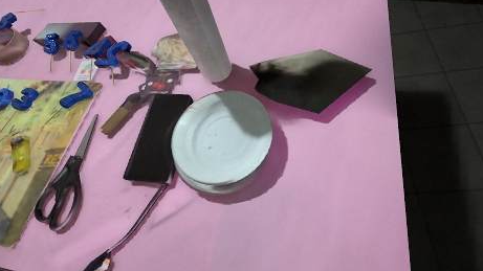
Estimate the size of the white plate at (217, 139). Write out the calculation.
Physical size ≈ 15.7 cm
Edges: (185, 174), (258, 101)
Apparent size = √((258 - 185)² + (174 - 101)²) = 103 px
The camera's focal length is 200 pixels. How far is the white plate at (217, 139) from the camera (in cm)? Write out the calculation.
Distance from the camera = focal length · physical size / apparent size = 200 · 15.7 / 103 = 30.5 cm
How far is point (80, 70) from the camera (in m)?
0.45
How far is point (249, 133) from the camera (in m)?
0.32
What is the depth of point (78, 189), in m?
0.34
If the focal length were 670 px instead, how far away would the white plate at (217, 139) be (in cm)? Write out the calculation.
Distance from the camera = focal length · physical size / apparent size = 670 · 15.7 / 103 = 102.1 cm
